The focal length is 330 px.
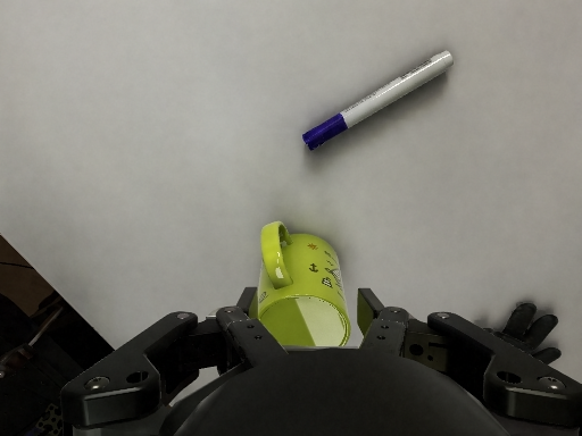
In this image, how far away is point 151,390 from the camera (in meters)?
0.089

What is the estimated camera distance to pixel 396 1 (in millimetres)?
249

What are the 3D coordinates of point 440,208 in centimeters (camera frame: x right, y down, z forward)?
(15.1, -1.0, 33.0)

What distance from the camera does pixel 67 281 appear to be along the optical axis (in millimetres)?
379

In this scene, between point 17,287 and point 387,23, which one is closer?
point 387,23

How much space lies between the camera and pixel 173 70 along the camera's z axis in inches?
10.76

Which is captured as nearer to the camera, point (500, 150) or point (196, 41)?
point (196, 41)

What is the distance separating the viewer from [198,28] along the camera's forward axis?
25.9 cm

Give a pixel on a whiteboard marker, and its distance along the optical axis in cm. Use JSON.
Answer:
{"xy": [390, 94], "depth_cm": 26.5}

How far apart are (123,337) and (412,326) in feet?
1.323

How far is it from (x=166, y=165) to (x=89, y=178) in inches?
3.12

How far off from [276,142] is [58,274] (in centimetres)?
29.5

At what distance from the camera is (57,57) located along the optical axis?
0.883ft

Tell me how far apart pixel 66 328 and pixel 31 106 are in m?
0.746

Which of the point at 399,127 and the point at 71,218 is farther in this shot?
the point at 71,218

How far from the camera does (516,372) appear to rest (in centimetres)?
9.4

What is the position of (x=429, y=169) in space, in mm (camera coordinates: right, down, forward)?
(131, -46, 311)

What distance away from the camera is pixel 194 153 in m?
0.306
